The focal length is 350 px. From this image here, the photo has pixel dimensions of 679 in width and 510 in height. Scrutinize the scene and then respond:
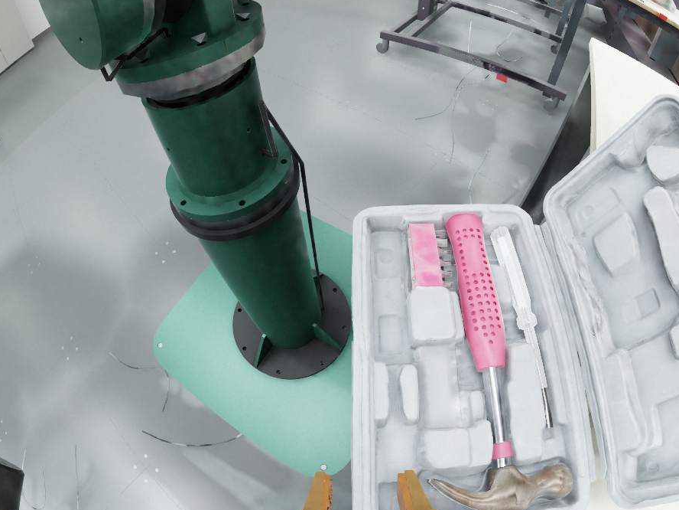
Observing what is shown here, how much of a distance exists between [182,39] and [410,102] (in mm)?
1488

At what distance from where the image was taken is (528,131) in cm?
139.9

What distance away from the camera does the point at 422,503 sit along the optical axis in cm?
10.8

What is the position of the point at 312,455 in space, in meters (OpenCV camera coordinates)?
(-0.053, 0.373, 0.577)

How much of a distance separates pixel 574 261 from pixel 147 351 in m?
1.09

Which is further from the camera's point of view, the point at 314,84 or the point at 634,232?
the point at 314,84

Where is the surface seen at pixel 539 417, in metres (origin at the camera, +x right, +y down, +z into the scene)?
(0.099, 0.083, 0.143)

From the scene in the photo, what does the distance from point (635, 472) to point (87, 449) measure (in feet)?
4.01

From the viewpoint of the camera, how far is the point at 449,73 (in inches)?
64.93

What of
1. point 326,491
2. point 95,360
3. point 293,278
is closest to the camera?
point 326,491

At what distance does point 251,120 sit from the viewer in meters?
0.26

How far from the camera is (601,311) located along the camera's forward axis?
0.517 ft

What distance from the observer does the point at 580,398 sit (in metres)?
0.14

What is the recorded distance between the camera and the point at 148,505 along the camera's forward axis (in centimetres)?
69.0

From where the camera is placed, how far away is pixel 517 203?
3.861 ft

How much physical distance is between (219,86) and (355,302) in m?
0.18

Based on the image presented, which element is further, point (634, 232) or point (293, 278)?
point (293, 278)
